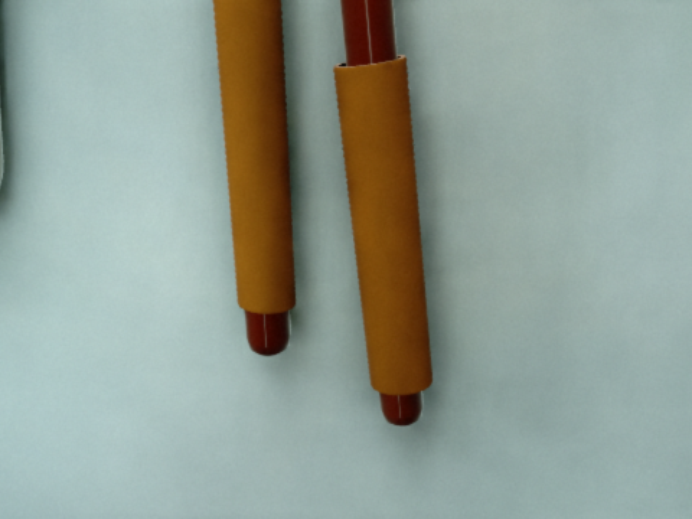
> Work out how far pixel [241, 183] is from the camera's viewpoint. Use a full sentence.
Pixel [241, 183] appears at a camera distance of 11 centimetres.
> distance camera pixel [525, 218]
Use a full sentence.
From the viewpoint of this photo, pixel [525, 218] is 12 centimetres away.
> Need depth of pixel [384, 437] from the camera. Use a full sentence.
From the viewpoint of this photo, pixel [384, 437] is 14 centimetres away.
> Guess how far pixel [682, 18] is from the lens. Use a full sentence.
From the viewpoint of this photo, pixel [682, 18] is 11 centimetres away.
